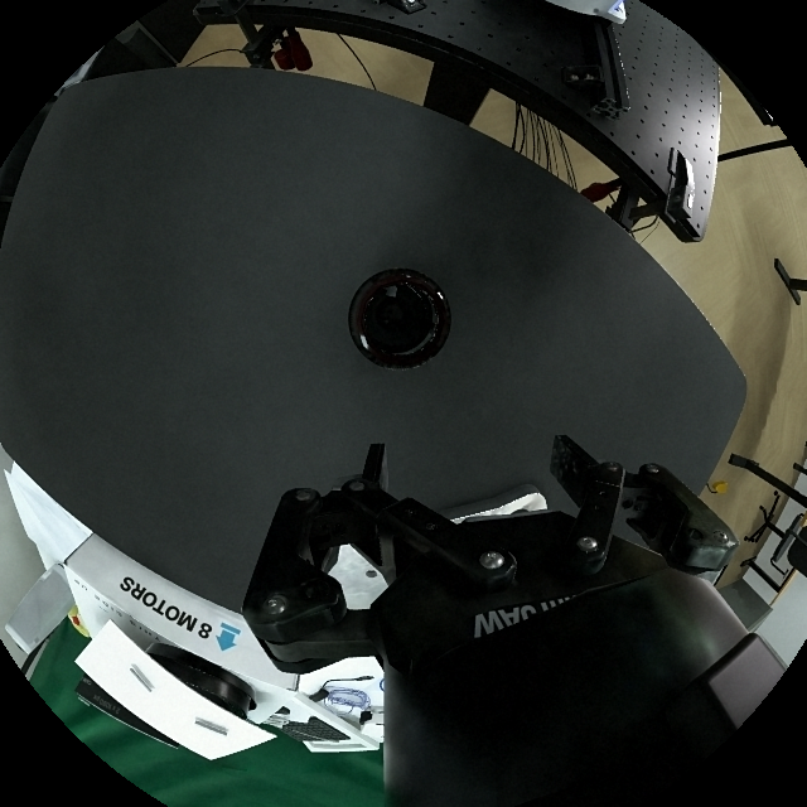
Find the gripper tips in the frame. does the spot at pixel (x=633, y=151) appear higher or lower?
Higher
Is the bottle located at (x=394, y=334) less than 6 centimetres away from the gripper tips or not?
No
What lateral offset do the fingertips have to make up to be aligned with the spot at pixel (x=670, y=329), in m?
Right: 0.29 metres
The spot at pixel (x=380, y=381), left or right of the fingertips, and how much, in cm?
Left: 5 centimetres
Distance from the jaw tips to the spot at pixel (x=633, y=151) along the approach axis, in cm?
10 centimetres
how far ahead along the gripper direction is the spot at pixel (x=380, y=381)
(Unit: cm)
13 centimetres
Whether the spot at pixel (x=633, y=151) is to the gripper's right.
Yes
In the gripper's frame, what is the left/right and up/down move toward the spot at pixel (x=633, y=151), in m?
Right: 0.20 metres; up: 0.26 metres
